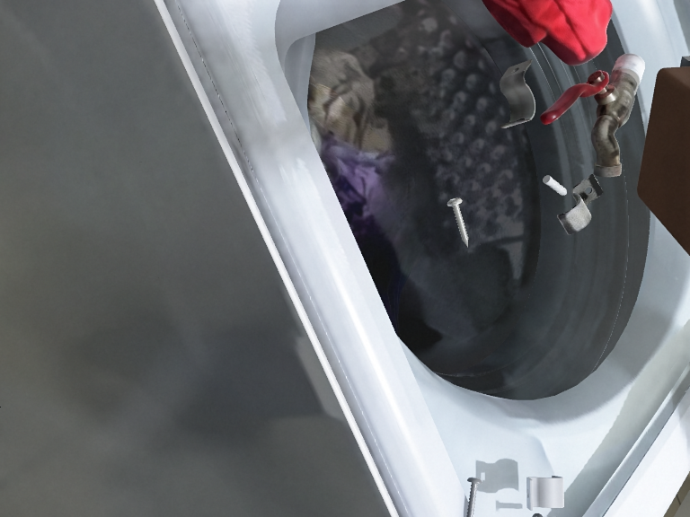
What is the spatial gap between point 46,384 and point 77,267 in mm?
187

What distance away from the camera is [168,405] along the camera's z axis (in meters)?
0.528

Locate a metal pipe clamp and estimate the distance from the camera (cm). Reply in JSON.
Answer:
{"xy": [516, 99], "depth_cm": 49.1}

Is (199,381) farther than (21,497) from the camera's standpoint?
No

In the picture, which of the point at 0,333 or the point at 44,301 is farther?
the point at 0,333

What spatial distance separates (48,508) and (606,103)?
68.3 cm

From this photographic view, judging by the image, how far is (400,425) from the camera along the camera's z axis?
15.56 inches

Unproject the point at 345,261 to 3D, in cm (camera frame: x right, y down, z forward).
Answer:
(0.0, 0.2, 38.2)

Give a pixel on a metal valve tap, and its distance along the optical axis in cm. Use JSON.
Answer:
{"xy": [607, 93], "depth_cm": 55.2}

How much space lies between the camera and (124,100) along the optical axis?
15.86 inches

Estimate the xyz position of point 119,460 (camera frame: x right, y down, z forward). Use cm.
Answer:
(-18.5, 16.5, 63.1)

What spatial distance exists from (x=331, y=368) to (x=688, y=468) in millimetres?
364

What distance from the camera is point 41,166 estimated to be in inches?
19.43

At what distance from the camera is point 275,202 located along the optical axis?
0.368 meters

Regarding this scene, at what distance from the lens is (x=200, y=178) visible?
0.390m

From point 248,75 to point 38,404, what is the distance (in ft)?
1.530

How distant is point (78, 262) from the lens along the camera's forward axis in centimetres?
52.0

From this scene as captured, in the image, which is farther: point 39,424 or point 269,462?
point 39,424

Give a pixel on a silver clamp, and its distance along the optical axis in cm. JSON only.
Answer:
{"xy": [570, 225], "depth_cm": 51.8}

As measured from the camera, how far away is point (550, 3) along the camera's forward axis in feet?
1.690
